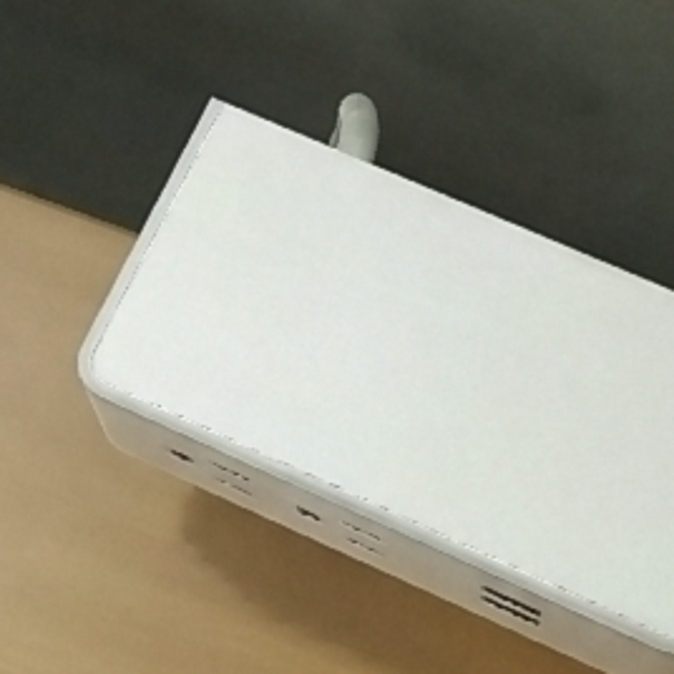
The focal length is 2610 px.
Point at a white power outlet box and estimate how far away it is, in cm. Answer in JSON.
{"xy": [491, 448], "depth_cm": 52.3}
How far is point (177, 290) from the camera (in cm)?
54.0
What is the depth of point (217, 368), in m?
0.534
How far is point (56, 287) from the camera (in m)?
0.629
